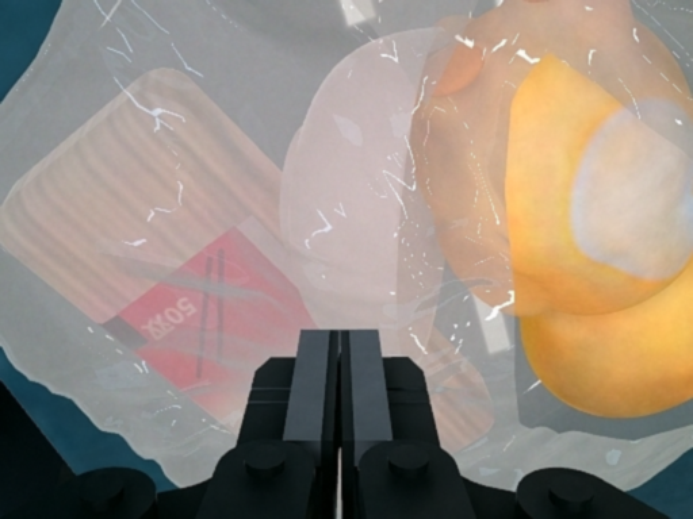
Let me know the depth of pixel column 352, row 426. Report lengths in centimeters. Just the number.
10.3
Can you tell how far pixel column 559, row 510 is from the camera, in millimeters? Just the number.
86
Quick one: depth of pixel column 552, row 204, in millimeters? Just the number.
244
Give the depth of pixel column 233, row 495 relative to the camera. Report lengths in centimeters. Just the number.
8.8
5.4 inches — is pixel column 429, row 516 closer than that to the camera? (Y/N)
Y
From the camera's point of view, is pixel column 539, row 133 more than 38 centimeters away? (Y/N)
N
